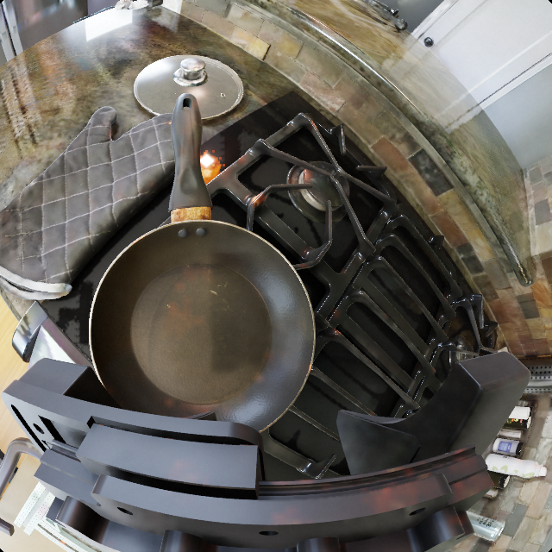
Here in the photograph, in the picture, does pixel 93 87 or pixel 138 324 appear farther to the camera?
pixel 93 87

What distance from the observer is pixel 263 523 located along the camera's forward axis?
0.069 ft

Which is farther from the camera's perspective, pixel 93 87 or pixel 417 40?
pixel 417 40

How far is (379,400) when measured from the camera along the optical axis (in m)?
0.370

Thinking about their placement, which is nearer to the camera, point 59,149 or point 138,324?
point 138,324

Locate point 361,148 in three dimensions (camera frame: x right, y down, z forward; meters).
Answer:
(0.172, -0.255, 0.475)

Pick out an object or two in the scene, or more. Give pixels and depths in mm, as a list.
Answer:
- frying pan (158, 318): 234 mm
- quilted oven mitt (105, 190): 272 mm
- stovetop (237, 190): 325 mm

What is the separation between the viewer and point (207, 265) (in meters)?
0.261

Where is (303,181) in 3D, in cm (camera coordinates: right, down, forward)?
(4.0, -13.7, 37.1)

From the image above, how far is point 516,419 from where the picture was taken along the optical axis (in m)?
0.479

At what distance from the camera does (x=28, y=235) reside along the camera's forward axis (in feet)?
0.763

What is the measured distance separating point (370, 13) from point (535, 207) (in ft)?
2.080

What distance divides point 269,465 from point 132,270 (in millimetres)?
293

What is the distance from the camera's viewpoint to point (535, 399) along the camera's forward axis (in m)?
0.497

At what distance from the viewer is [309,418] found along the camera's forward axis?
0.886ft

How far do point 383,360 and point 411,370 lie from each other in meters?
0.104

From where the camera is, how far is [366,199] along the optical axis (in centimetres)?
43.9

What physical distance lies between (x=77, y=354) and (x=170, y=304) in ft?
0.469
